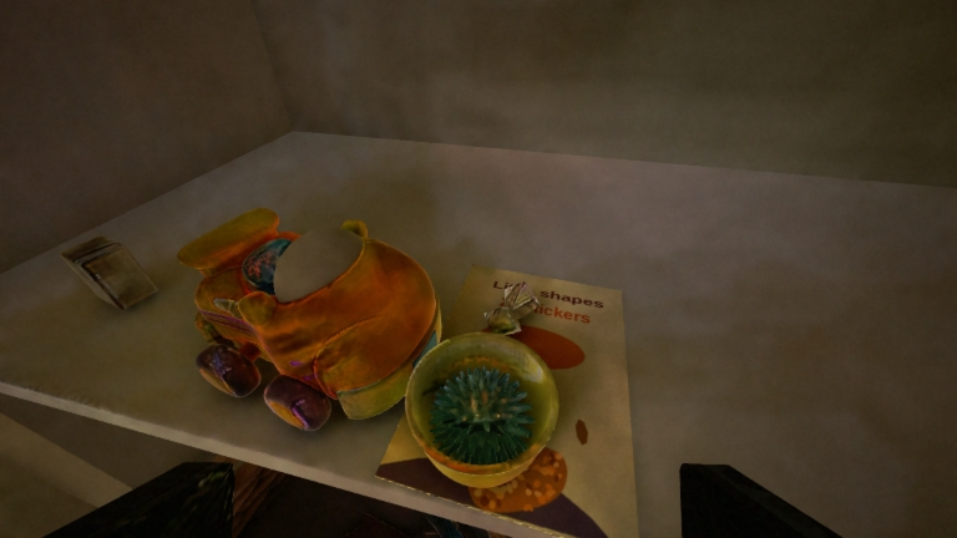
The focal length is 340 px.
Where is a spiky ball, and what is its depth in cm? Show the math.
Position in the image: (485, 421)
Edge pixels: (431, 420), (519, 413)
Span in pixels = √((519 - 431)² + (420 - 413)²) = 88 px
True span ≈ 3.6 cm
Depth = focal length · true span / span in pixels = 340 · 3.6 / 88 = 13.9 cm
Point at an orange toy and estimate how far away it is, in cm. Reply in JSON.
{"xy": [340, 348], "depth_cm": 13.5}
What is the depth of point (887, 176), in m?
0.365
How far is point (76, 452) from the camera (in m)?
0.300
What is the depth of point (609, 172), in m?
0.383
